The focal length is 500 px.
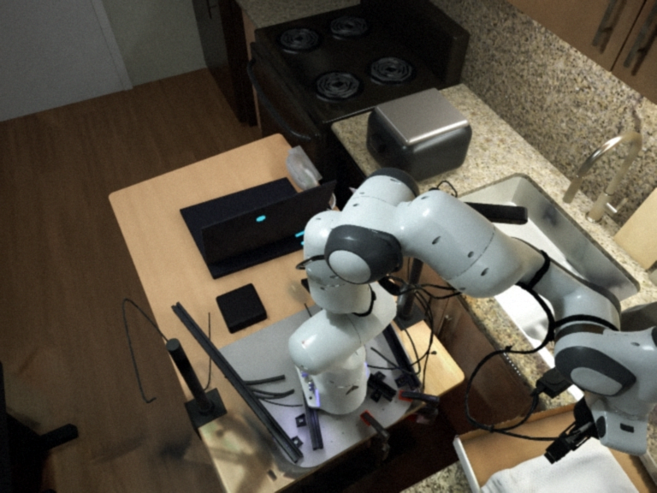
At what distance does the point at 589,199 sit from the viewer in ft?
5.483

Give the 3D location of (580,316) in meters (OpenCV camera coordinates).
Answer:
(0.397, 0.110, 0.791)

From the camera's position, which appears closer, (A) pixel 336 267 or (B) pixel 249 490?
(A) pixel 336 267

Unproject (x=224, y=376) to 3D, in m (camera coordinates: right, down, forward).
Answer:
(-0.287, 0.358, 1.387)

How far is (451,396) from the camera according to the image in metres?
1.838

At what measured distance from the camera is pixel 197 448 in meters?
2.010

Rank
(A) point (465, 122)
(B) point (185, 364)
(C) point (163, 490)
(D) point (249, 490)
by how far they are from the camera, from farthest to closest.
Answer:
(C) point (163, 490)
(A) point (465, 122)
(D) point (249, 490)
(B) point (185, 364)

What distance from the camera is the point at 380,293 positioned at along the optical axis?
1038 millimetres

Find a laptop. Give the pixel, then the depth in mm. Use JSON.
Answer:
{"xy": [277, 224], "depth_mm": 1529}

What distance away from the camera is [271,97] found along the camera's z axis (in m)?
2.331

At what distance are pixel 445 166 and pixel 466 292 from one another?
99.8 cm

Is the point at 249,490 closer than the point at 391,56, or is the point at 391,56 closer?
the point at 249,490

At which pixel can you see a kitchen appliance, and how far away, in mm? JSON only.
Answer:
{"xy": [429, 121], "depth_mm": 1590}

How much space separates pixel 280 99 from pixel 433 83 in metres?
0.663

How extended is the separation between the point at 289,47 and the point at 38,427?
1.923 meters

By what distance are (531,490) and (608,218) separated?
3.112 feet

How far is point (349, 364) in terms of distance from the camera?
3.531 feet

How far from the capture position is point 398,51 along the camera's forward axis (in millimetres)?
2204

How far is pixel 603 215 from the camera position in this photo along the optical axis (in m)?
1.629
